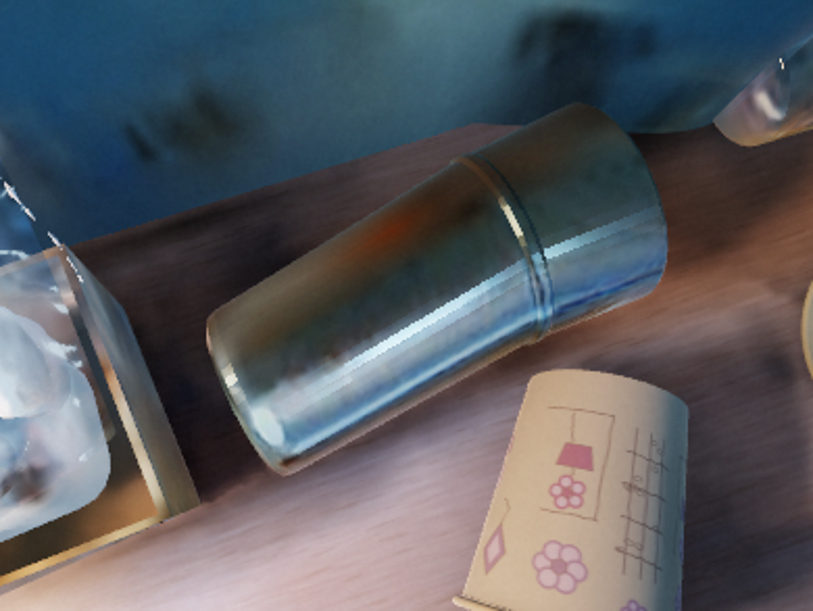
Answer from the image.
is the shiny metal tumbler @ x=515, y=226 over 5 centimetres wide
Yes.
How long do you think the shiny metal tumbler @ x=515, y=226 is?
11.3 centimetres.
